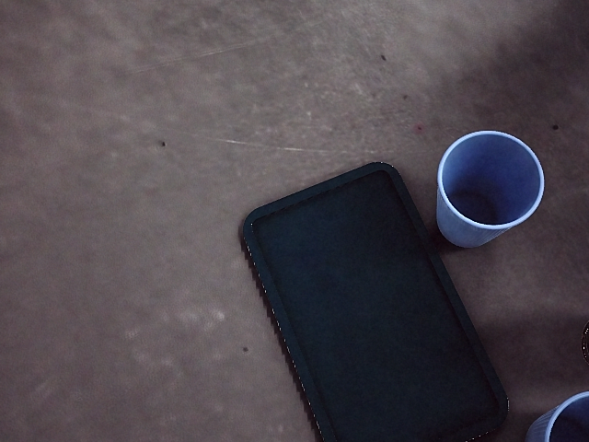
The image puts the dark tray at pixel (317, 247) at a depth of 645 mm.
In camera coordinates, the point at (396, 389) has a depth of 602 mm.
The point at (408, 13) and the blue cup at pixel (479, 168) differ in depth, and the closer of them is the blue cup at pixel (479, 168).
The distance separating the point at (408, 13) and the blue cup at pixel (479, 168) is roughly 207 mm.
